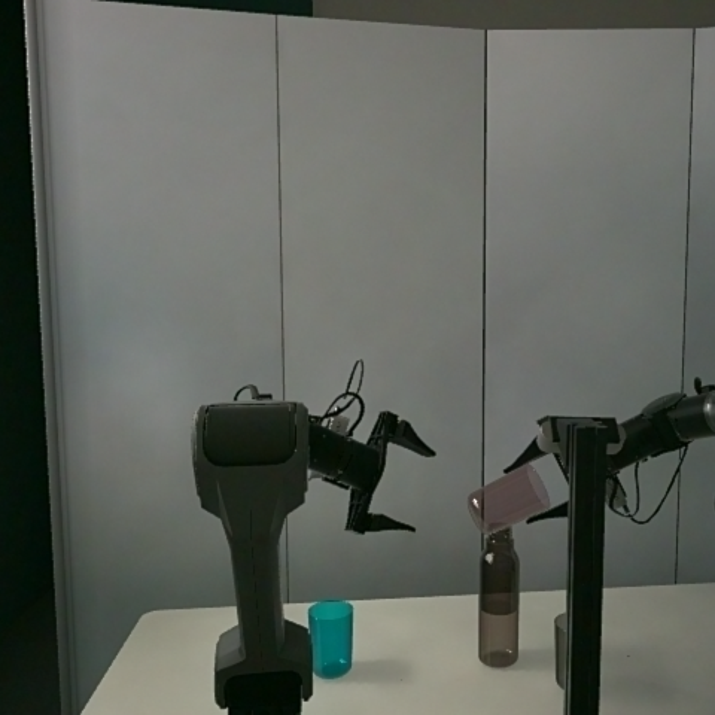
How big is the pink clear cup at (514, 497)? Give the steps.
Actual size ≈ 11.1 cm
Endpoints: (472, 518), (543, 483)
Size in pixels = √((543 - 472)² + (518 - 483)²) = 79 px
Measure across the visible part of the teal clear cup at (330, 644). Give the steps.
Actual size ≈ 11.6 cm
Endpoints: (330, 600), (330, 678)
Size in pixels = 678 - 600 = 78 px
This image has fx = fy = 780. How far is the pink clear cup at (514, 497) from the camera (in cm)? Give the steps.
Distance from the camera = focal length · actual size / size in pixels = 780 · 11.1 / 79 = 109.6 cm
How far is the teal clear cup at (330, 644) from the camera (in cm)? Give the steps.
Distance from the camera = focal length · actual size / size in pixels = 780 · 11.6 / 78 = 116.0 cm
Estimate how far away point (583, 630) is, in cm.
75.9
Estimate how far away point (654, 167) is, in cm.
156.8
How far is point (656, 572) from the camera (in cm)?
165.4
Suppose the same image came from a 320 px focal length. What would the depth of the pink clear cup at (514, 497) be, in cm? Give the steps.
Distance from the camera = focal length · actual size / size in pixels = 320 · 11.1 / 79 = 45.0 cm
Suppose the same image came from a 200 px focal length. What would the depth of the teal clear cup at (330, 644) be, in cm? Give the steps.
Distance from the camera = focal length · actual size / size in pixels = 200 · 11.6 / 78 = 29.7 cm
